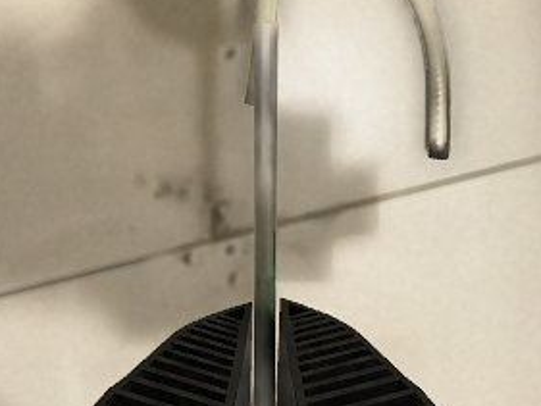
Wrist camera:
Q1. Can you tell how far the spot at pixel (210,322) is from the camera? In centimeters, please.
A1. 12.6 centimeters.

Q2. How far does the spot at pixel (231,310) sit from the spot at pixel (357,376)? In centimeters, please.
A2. 3.4 centimeters.

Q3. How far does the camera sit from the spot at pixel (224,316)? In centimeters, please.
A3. 12.8 centimeters.

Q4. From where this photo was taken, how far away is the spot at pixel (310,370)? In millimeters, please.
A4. 108 millimeters.

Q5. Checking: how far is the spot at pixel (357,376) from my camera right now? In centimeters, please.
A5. 10.7 centimeters.

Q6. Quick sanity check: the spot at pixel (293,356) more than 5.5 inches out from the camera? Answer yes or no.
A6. No.

